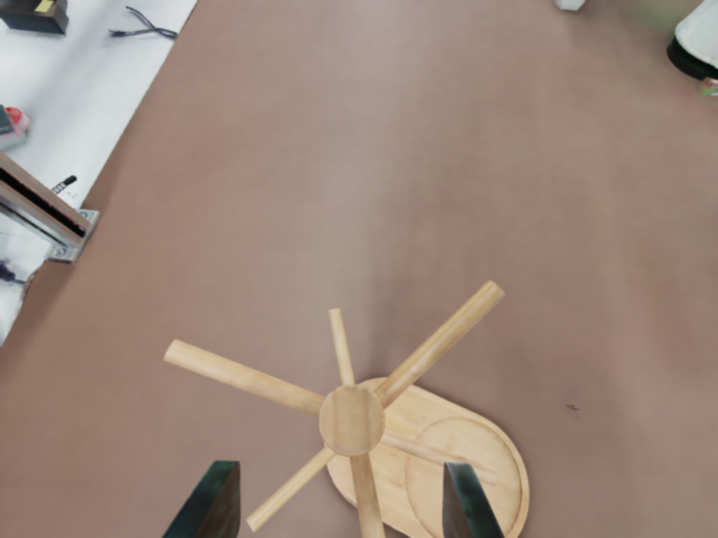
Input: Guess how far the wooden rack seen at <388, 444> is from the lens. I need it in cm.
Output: 24.4 cm
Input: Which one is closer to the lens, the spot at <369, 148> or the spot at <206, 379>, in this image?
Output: the spot at <206, 379>
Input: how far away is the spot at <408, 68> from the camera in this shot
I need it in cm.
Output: 64.9 cm
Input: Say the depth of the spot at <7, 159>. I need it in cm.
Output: 36.9 cm
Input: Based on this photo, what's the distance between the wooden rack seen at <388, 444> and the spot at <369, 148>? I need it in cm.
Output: 45.1 cm
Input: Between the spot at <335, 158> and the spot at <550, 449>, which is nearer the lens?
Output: the spot at <550, 449>
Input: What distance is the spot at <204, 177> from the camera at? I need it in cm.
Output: 54.0 cm
